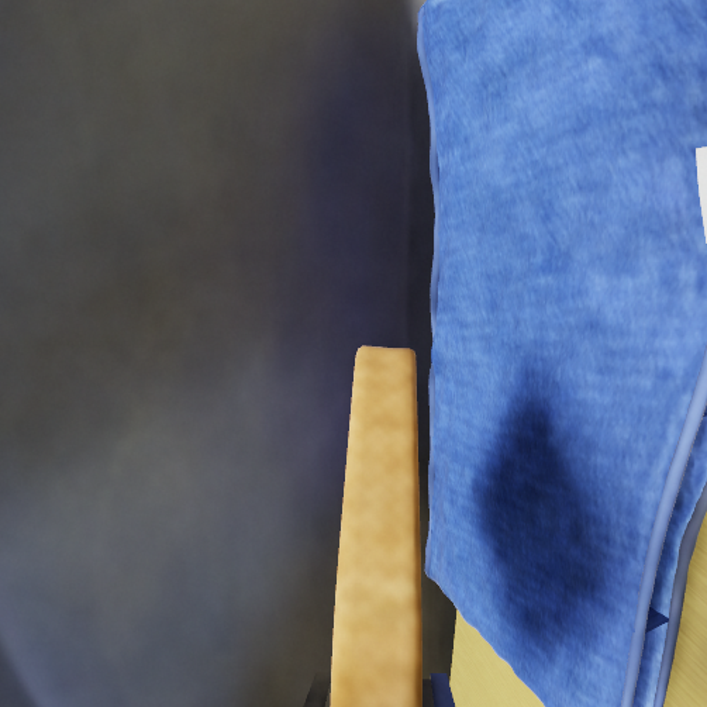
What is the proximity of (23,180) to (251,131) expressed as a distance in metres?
0.12

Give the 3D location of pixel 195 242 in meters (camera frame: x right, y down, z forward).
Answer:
(-0.076, -0.056, 0.243)

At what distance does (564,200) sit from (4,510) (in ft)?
0.81

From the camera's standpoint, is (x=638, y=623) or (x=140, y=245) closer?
(x=638, y=623)

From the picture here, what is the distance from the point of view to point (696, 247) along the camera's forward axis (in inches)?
5.14

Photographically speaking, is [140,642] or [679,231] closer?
[679,231]

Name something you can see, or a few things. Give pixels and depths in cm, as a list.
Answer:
- bread slice [382,704]: 7.3 cm
- blue folded towel [602,478]: 17.0 cm

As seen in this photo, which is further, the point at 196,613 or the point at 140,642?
the point at 196,613

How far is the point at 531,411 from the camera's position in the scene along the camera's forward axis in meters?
0.21

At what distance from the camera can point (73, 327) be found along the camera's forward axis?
7.95 inches

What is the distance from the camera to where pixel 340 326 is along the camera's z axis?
0.32 meters

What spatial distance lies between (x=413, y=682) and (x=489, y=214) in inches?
7.67

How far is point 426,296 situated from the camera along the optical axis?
1.177ft

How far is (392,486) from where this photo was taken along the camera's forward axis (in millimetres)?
107

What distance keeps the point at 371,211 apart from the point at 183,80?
137 mm

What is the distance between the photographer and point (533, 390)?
208mm

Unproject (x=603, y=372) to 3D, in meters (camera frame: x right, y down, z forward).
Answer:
(0.088, 0.004, 0.170)

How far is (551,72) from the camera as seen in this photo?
16.8cm
